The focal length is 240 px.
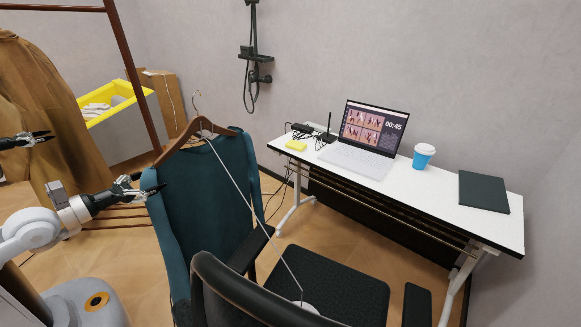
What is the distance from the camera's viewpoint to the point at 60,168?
4.701 feet

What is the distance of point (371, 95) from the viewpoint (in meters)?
1.439

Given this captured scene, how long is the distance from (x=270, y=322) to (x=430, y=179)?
3.707 feet

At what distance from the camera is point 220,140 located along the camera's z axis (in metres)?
0.899

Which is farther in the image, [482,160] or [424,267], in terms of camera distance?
[424,267]

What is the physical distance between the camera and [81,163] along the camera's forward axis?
5.198 ft

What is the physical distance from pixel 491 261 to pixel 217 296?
1.562 metres

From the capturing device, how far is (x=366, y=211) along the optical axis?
160.3 cm

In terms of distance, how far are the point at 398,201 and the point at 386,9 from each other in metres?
0.971

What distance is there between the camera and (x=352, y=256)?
165.0 centimetres

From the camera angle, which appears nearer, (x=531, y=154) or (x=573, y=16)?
(x=573, y=16)

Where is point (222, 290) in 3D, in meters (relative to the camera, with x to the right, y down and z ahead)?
(-0.082, 0.154, 0.287)

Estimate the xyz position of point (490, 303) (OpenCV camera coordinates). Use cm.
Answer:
(91.2, 63.7, 107.9)

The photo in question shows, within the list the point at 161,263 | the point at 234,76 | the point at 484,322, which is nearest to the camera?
the point at 484,322

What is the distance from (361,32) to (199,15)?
5.175 feet

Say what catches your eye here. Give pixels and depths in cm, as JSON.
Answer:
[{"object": "dark rectangular slab", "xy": [474, 190], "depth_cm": 106.3}, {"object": "laptop", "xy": [357, 128], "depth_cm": 133.7}, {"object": "paper cup", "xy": [420, 159], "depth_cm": 117.0}, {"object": "thin grey stand", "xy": [307, 307], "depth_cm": 89.5}, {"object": "brown hanger", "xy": [190, 126], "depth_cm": 75.4}, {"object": "dark brown clothes rack", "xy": [124, 47], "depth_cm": 125.1}]

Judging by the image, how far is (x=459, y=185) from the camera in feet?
3.582

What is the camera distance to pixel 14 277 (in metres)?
0.806
